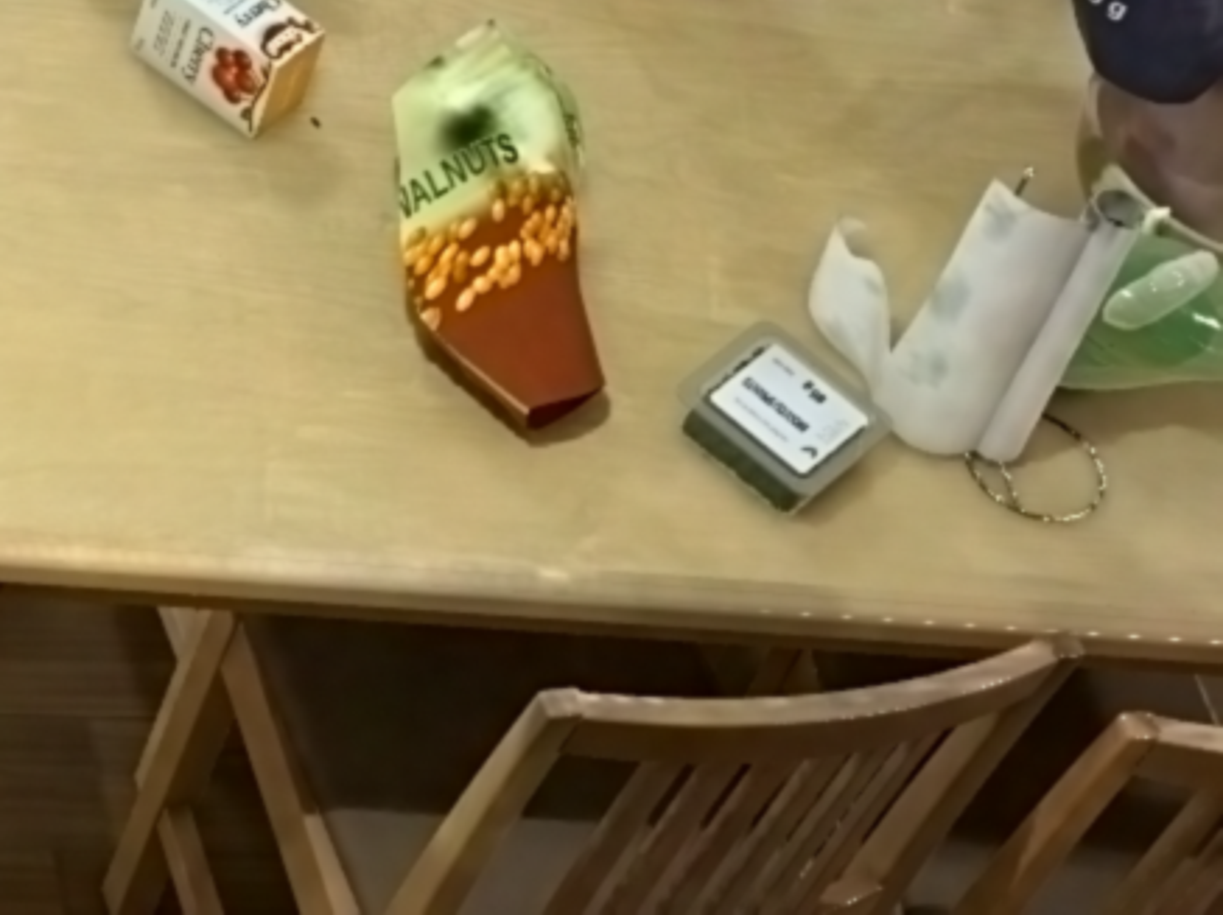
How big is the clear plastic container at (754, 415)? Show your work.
Physical size: about 14.1 cm
Edge pixels: (708, 360), (844, 472)
Size in the image = sqrt((844 - 708)^2 + (472 - 360)^2) = 176 px
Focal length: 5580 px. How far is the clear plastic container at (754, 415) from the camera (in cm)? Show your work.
Distance = focal length * physical size / size in the image = 5580 * 14.1 / 176 = 447.0 cm
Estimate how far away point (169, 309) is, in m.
4.346
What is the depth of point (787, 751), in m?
4.098
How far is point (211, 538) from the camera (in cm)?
418.5
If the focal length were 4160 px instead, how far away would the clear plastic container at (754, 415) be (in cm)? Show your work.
Distance = focal length * physical size / size in the image = 4160 * 14.1 / 176 = 333.3 cm
